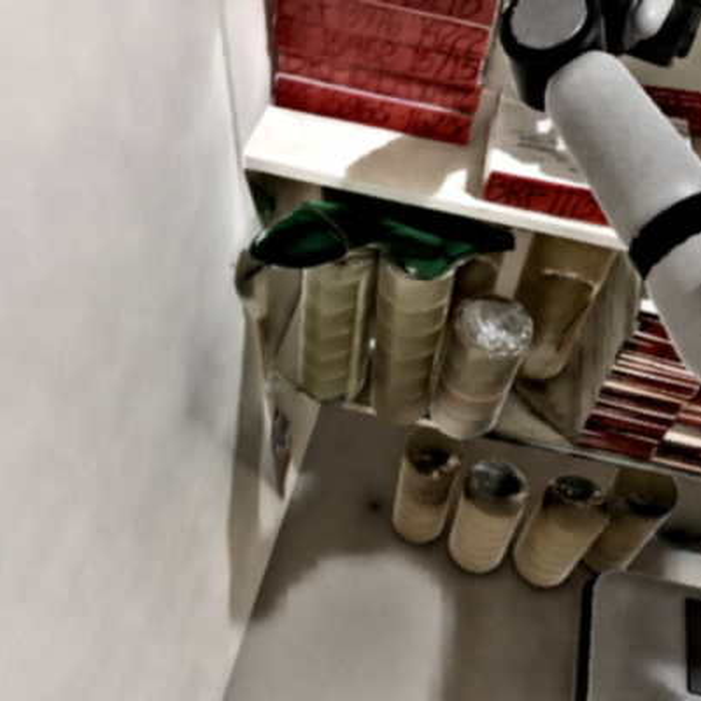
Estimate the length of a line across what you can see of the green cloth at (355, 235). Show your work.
True span ≈ 27.5 cm
Endpoints: (268, 229), (515, 247)
Span in the image = √((515 − 268)² + (247 − 229)²) = 248 px
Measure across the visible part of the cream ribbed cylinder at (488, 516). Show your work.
True span ≈ 10.5 cm
Endpoints: (457, 508), (516, 524)
Span in the image = √((516 − 457)² + (524 − 508)²) = 61 px
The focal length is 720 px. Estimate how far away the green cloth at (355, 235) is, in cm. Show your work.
Distance = focal length × true span / span in the image = 720 × 27.5 / 248 = 79.8 cm
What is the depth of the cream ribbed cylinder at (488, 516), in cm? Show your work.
Distance = focal length × true span / span in the image = 720 × 10.5 / 61 = 123.9 cm
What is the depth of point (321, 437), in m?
1.565
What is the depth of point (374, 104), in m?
0.796
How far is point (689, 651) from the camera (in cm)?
115.1
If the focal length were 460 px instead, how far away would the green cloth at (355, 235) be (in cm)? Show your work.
Distance = focal length × true span / span in the image = 460 × 27.5 / 248 = 51.0 cm
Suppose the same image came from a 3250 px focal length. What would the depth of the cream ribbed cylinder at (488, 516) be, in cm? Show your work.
Distance = focal length × true span / span in the image = 3250 × 10.5 / 61 = 559.4 cm
